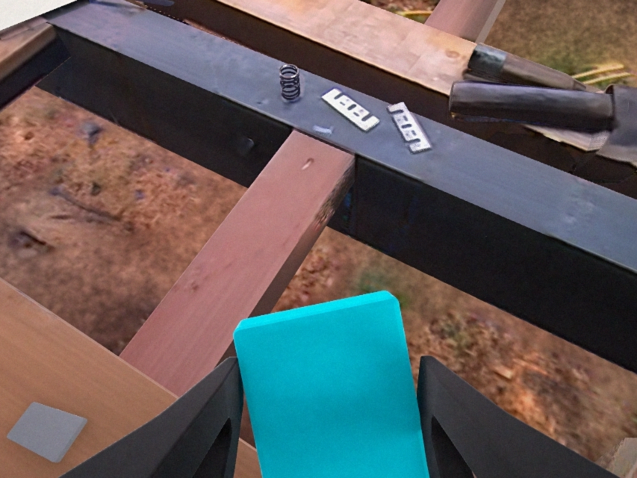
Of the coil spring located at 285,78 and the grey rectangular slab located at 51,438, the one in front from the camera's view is the grey rectangular slab.
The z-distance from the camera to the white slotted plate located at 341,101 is 22.3 inches.
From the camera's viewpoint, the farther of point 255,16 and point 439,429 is point 255,16.
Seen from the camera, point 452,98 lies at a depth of 24.1 inches.
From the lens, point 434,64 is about 26.5 inches away.
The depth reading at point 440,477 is 3.6 inches.
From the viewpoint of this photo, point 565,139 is 23.5 inches away.
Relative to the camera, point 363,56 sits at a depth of 27.0 inches.
